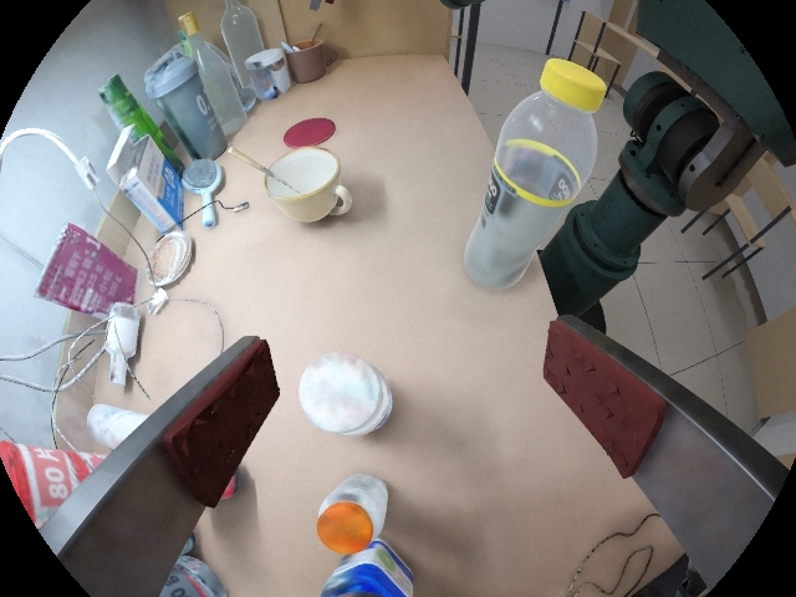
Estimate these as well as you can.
pixel (x=74, y=287) separation from fingertips ... 428 millimetres
the clear drink bottle near (x=539, y=177) separation from fingertips ... 157 millimetres
the purple packet near (x=75, y=279) separation from fingertips ... 428 millimetres
